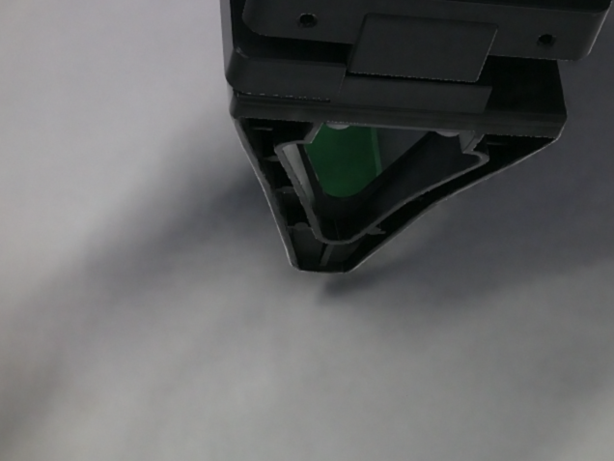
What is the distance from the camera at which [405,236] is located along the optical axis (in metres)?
0.474

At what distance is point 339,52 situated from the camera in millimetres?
392

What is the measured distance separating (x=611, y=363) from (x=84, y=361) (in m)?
0.123

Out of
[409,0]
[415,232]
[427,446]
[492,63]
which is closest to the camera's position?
[409,0]

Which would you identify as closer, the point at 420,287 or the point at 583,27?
the point at 583,27

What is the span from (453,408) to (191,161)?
10.2 centimetres

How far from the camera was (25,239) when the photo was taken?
521 mm

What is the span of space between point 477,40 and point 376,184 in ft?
0.224

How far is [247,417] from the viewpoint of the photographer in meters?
0.465

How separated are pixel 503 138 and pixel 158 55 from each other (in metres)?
0.137

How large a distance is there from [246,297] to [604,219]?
0.081 meters

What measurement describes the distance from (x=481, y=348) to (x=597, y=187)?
0.042 metres

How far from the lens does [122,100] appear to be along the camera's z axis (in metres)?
0.533

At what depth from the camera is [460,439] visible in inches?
17.35

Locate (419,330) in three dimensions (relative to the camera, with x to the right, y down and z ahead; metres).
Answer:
(0.023, 0.021, 0.459)

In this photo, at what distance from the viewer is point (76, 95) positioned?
54.1 centimetres

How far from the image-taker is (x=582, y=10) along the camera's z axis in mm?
385

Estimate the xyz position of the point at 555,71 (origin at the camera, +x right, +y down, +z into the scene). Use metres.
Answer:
(0.046, -0.030, 0.413)

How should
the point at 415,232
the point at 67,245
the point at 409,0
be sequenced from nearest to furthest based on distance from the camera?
the point at 409,0 < the point at 415,232 < the point at 67,245

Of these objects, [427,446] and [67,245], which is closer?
[427,446]

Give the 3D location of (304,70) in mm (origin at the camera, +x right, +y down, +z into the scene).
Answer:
(0, -28, 390)

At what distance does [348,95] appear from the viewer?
397mm

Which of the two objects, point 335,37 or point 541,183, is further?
point 541,183
